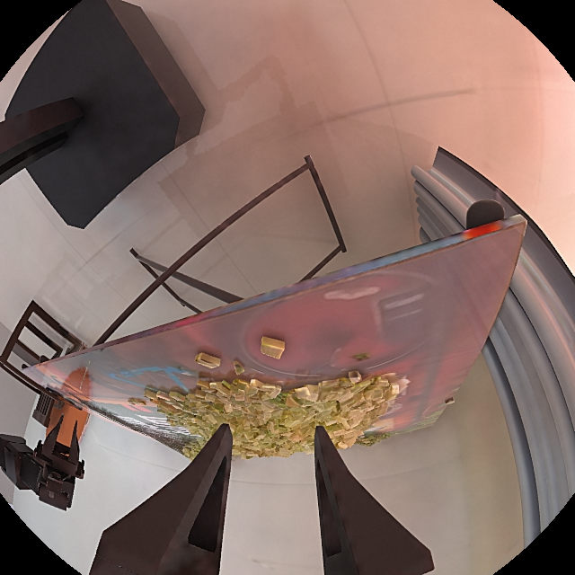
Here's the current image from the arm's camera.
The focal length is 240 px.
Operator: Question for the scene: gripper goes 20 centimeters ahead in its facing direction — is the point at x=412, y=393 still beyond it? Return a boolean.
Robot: False
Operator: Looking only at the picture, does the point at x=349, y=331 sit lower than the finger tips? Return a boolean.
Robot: False.
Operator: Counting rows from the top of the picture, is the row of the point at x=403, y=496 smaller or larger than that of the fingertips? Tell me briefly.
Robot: The row number is larger for the point at x=403, y=496.
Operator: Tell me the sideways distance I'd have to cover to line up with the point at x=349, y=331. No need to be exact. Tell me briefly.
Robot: About 5 centimeters to the right.
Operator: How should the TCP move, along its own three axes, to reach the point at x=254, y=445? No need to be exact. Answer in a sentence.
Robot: In the gripper's frame, the offset from the fingertips to the point at x=254, y=445 is 5 centimeters to the left, 27 centimeters down and 15 centimeters forward.
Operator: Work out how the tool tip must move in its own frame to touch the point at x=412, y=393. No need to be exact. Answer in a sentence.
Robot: In the end effector's own frame, reaching the point at x=412, y=393 takes a move of 19 centimeters to the right, 15 centimeters down and 14 centimeters forward.
